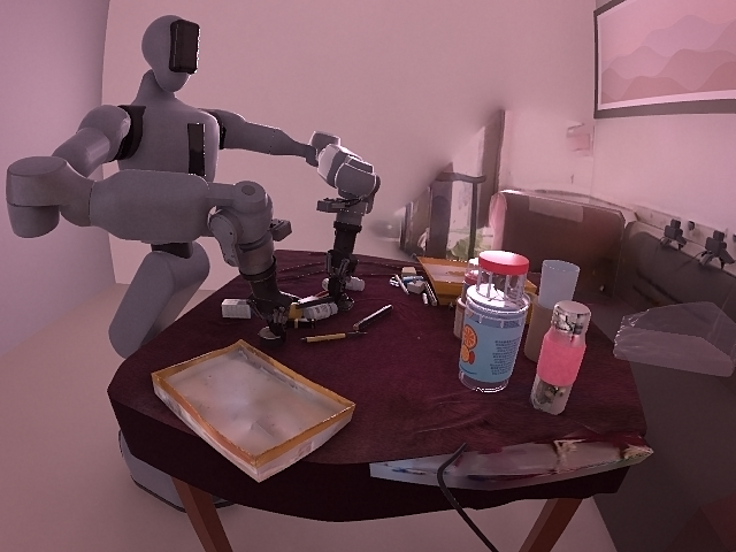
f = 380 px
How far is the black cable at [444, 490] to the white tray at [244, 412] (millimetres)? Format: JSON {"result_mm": 320}
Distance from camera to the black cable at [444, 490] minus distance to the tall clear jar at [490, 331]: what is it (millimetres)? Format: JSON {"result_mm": -139}
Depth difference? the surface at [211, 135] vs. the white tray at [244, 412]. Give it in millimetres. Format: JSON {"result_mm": 364}
